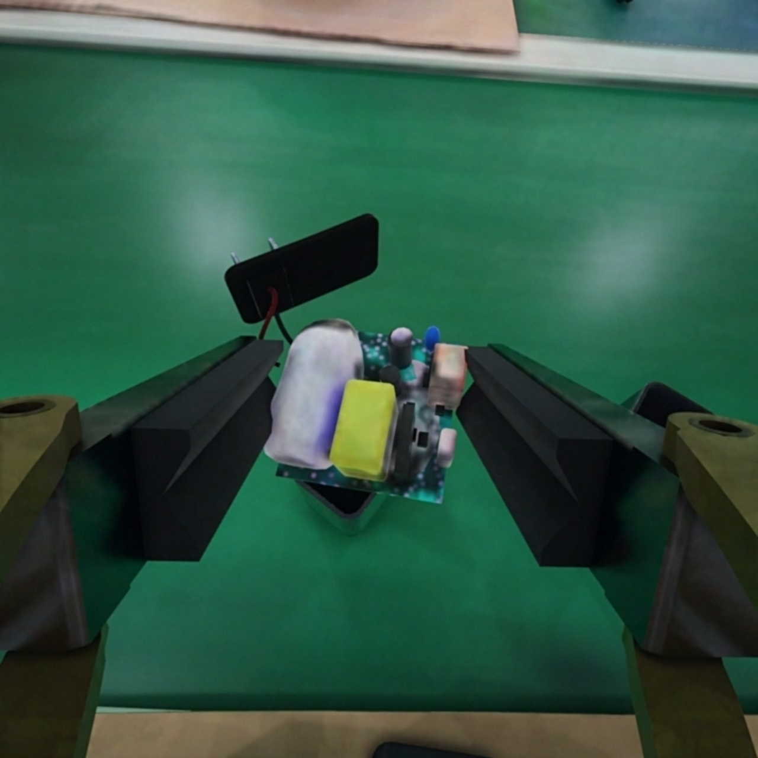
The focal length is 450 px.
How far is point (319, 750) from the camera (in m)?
0.154
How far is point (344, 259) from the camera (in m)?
0.144
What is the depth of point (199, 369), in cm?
8.5
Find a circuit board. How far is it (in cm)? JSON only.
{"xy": [329, 436], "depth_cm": 11.1}
